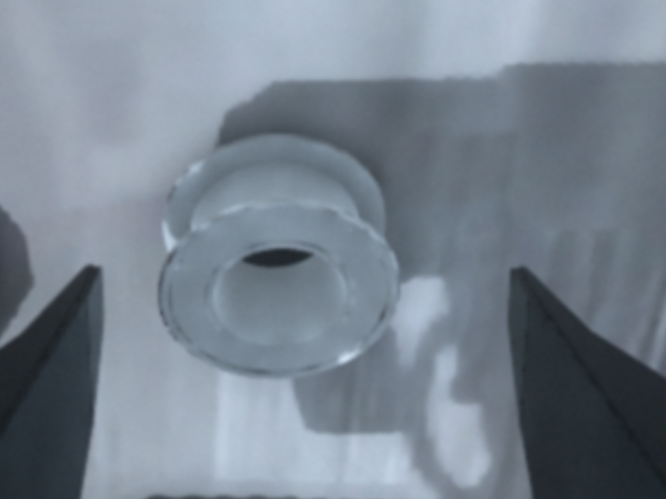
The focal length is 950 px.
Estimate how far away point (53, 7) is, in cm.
17.1
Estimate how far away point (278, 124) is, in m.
0.187
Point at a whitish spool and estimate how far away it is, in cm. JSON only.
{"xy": [295, 205], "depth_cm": 16.9}
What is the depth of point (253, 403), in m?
0.235
